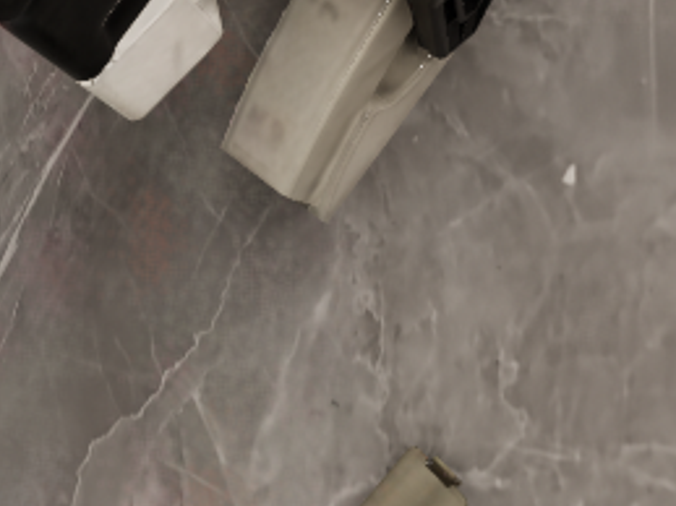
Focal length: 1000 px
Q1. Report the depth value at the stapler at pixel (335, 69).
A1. About 24.9 cm

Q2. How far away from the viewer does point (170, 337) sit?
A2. About 37.3 cm

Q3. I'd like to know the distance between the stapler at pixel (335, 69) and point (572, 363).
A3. About 12.0 cm

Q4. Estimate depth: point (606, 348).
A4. About 30.5 cm

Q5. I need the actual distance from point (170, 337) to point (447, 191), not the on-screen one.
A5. About 11.7 cm

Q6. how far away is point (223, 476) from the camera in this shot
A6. About 35.1 cm

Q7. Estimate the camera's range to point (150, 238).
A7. About 38.7 cm

